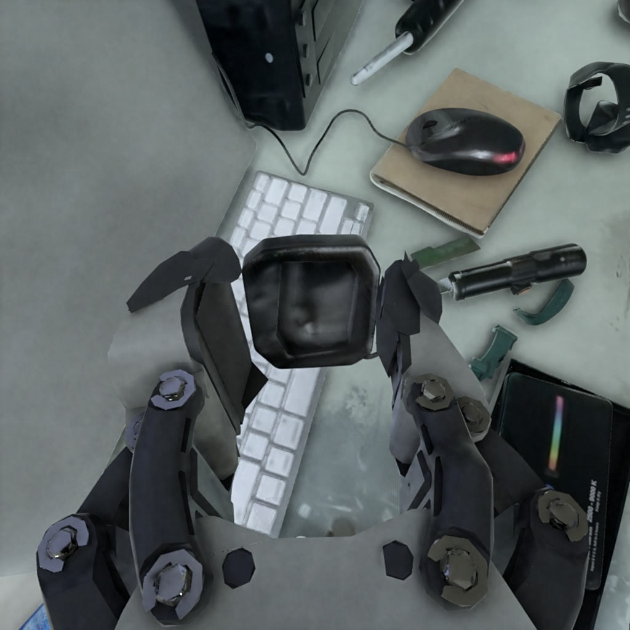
What's the distance to the black flashlight at x=553, y=259 from the camera position in cm?
approximately 30.2 cm

Which side of the fingers is the black flashlight at x=553, y=259 on, and how far over in cm?
right: 19.2 cm

Would moving the gripper 18 cm in its pointing direction leave it still before the black watch at x=610, y=117? Write 1 for yes and 0 for no.
1

In the direction the gripper is pointing, how far off is the short green watch strap at x=560, y=301 in cm?
approximately 10.7 cm

From the jaws, how far left or right is the short green watch strap at x=560, y=301 in cm?
right: 20.4 cm

how far do the fingers have to go forward to get to the black mouse at x=469, y=128
Report lengths in cm.
approximately 23.3 cm

Which side of the fingers is the black watch at x=610, y=117 on, and how far over in cm?
right: 29.0 cm

